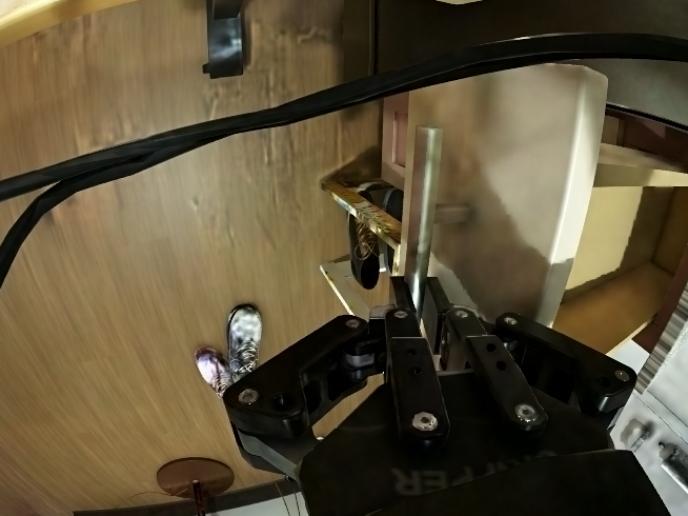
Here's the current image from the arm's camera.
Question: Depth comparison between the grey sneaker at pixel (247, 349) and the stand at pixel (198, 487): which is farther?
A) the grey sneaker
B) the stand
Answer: B) the stand

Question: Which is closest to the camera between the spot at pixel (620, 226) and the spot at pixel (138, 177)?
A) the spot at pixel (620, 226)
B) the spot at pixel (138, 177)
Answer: A) the spot at pixel (620, 226)

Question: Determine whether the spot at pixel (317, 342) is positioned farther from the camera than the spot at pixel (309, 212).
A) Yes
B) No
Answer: B) No

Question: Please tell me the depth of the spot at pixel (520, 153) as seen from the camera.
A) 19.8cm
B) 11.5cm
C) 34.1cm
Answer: B) 11.5cm

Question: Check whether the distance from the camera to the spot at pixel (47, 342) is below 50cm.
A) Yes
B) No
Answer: B) No

